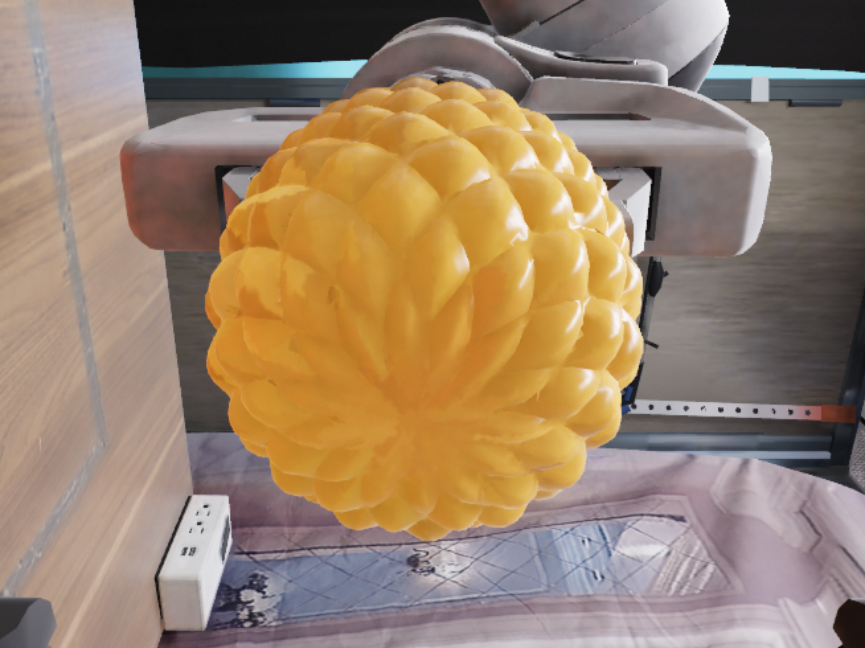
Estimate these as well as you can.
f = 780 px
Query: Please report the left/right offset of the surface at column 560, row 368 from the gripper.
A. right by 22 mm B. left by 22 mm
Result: A.
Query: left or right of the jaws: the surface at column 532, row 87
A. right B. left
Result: A.
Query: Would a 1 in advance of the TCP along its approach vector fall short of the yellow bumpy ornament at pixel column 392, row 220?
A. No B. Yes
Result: B.
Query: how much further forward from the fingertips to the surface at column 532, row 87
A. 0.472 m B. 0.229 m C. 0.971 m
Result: B.
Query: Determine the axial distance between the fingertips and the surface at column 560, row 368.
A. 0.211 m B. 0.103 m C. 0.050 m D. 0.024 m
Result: C.
